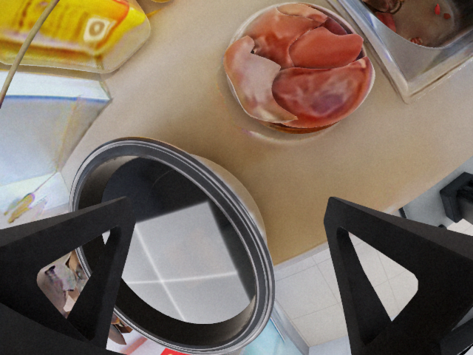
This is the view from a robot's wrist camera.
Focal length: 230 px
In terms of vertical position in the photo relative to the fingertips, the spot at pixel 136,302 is further down.
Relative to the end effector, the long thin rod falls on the left.
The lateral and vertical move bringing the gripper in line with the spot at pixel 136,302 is 135 mm left and 216 mm down.
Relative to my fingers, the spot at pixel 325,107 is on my right.
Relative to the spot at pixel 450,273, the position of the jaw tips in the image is higher.
